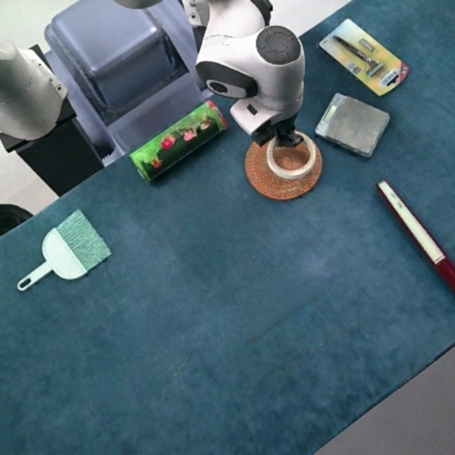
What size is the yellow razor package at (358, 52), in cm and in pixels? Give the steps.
Physical size ≈ 19.0 cm
Edges: (332, 30), (397, 84)
Apparent size = √((397 − 332)² + (84 − 30)²) = 85 px
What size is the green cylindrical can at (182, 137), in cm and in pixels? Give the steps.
Physical size ≈ 20.6 cm
Edges: (137, 169), (220, 112)
Apparent size = √((220 − 137)² + (169 − 112)²) = 101 px
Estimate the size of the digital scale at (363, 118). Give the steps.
Physical size ≈ 12.7 cm
Edges: (325, 111), (380, 137)
Apparent size = √((380 − 325)² + (137 − 111)²) = 61 px
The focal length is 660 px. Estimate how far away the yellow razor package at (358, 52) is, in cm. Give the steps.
Distance = focal length × physical size ÷ apparent size = 660 × 19.0 ÷ 85 = 147.5 cm
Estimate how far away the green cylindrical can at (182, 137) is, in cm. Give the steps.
Distance = focal length × physical size ÷ apparent size = 660 × 20.6 ÷ 101 = 134.6 cm
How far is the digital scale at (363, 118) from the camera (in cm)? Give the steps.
Distance = focal length × physical size ÷ apparent size = 660 × 12.7 ÷ 61 = 137.4 cm
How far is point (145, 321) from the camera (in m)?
1.31
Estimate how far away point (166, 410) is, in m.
1.26
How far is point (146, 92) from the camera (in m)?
1.62
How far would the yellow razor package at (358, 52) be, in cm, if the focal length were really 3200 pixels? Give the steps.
Distance = focal length × physical size ÷ apparent size = 3200 × 19.0 ÷ 85 = 715.3 cm
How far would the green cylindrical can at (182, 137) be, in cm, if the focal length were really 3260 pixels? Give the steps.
Distance = focal length × physical size ÷ apparent size = 3260 × 20.6 ÷ 101 = 664.9 cm
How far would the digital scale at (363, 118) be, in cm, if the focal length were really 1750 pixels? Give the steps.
Distance = focal length × physical size ÷ apparent size = 1750 × 12.7 ÷ 61 = 364.3 cm
